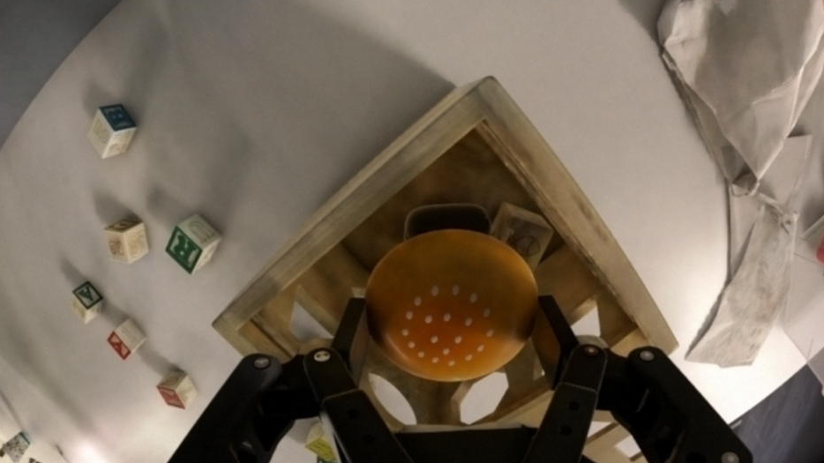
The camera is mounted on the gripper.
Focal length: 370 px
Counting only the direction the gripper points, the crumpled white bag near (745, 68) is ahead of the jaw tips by 75 millimetres.
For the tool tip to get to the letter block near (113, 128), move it 262 millimetres left, 82 millimetres up and 80 millimetres forward.
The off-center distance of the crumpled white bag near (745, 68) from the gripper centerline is 230 millimetres right.
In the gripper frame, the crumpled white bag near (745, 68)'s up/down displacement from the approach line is 128 millimetres up.
